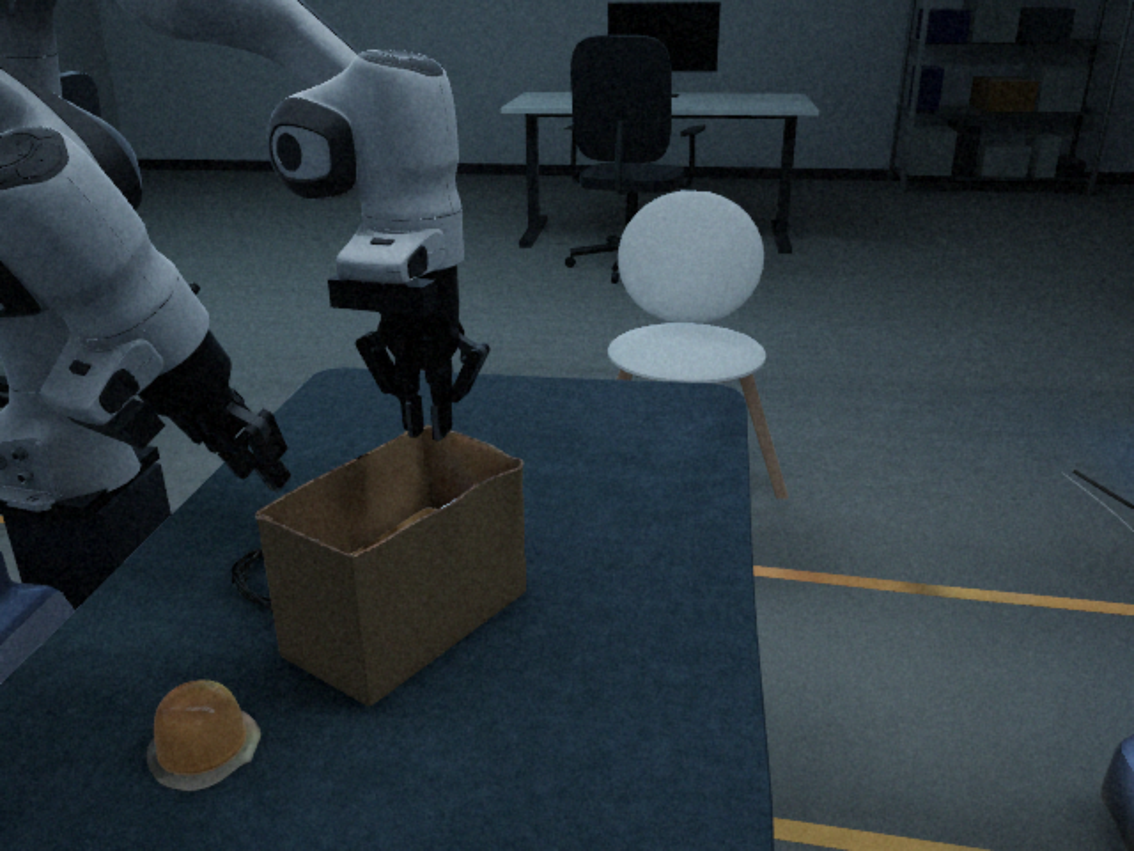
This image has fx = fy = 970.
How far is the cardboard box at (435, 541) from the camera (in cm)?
92.6
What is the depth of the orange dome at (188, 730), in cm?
80.7
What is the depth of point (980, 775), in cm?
180.3
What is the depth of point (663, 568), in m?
1.09
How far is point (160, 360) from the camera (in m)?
0.72
